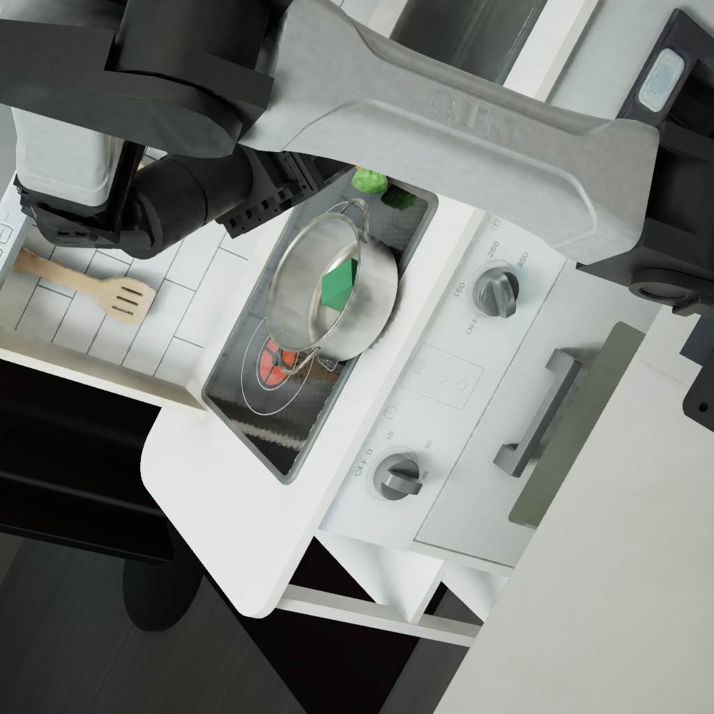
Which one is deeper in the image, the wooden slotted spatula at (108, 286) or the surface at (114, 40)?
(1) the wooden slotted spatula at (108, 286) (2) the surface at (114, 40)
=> 1
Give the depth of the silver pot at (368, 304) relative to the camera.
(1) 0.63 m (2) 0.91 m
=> 2
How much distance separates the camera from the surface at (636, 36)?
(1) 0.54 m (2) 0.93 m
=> 2
